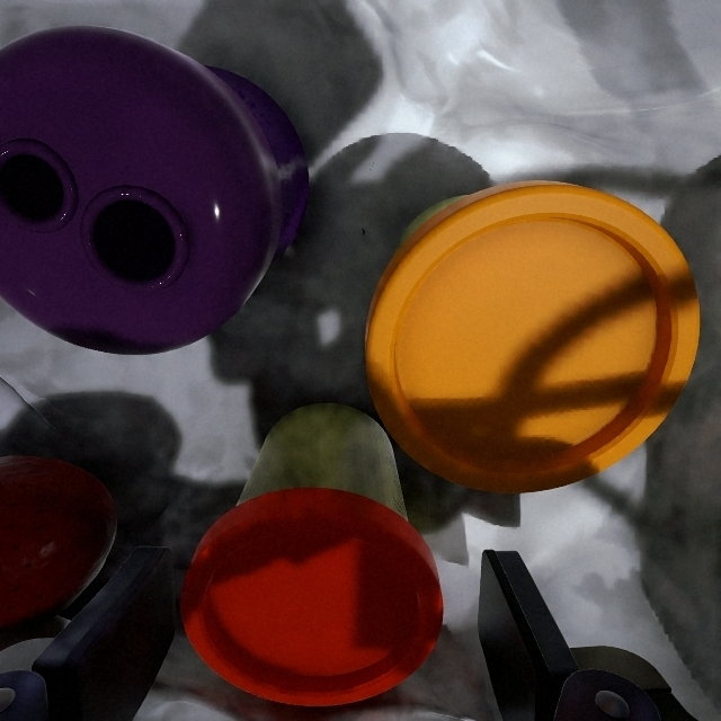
Of the surface at (239, 312) and the purple container at (104, 122), the one farther from the camera is the surface at (239, 312).
The straight-line distance between the surface at (569, 559) and the purple container at (104, 122) is 0.126 meters.
In this image, the depth of the surface at (612, 114) is roughly 0.103 meters.
